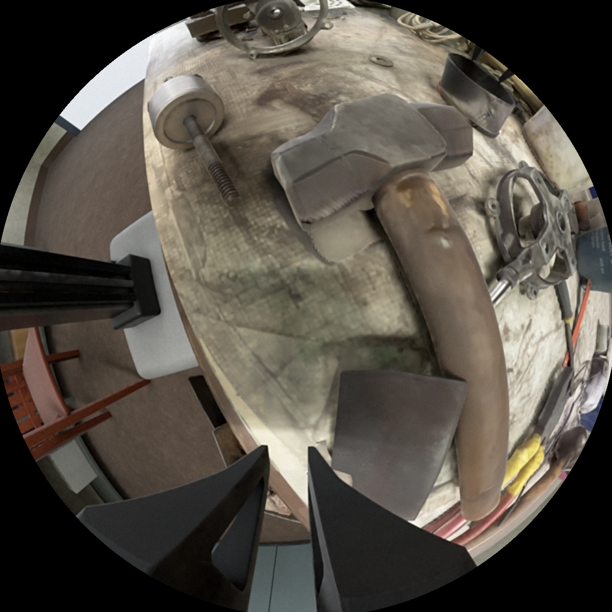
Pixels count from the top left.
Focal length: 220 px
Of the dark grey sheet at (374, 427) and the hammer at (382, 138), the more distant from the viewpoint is the dark grey sheet.
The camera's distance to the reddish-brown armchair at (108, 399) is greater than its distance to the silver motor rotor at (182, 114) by thirty-seven centimetres.
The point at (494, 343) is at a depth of six centimetres.
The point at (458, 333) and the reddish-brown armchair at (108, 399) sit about eighty-four centimetres from each other.
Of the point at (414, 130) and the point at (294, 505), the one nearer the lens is the point at (414, 130).
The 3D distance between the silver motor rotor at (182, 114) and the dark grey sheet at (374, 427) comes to eighteen centimetres.
